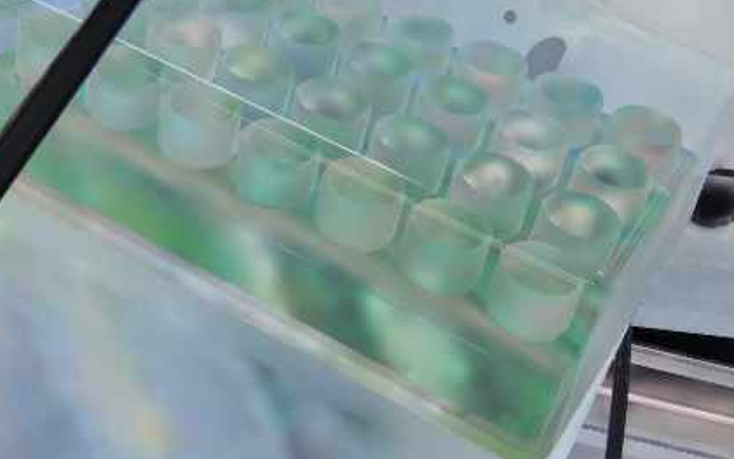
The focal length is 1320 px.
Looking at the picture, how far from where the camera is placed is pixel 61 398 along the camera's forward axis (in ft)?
0.886

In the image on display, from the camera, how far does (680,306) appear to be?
16.51 inches

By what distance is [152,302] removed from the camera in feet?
0.789

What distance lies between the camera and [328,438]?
9.29 inches

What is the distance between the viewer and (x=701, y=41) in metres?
0.389

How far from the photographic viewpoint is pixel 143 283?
0.783ft

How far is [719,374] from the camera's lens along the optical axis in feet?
1.450
